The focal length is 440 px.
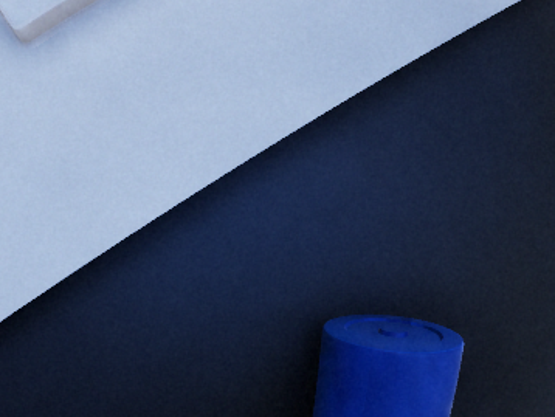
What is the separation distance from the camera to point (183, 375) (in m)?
0.099

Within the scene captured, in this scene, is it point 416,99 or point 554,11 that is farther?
point 554,11

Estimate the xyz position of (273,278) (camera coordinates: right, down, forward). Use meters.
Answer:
(-0.001, 0.017, 0.105)

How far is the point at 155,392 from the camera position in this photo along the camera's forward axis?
0.317 feet

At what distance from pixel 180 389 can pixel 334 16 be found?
3.93 inches

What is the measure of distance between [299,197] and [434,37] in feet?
0.195

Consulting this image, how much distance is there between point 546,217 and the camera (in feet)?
0.430

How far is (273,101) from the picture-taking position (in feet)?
0.323

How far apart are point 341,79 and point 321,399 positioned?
0.073 meters

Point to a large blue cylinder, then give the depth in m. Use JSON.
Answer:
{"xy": [375, 379], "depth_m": 0.080}

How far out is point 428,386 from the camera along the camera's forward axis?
7.9cm

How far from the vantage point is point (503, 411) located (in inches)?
5.02

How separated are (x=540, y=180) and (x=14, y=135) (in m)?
0.152

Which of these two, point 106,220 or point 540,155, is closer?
point 106,220

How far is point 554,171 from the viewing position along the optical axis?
13.2cm

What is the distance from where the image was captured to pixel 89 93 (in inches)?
3.44

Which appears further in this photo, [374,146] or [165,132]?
[374,146]

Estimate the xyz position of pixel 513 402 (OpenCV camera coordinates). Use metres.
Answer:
(0.087, 0.061, 0.129)
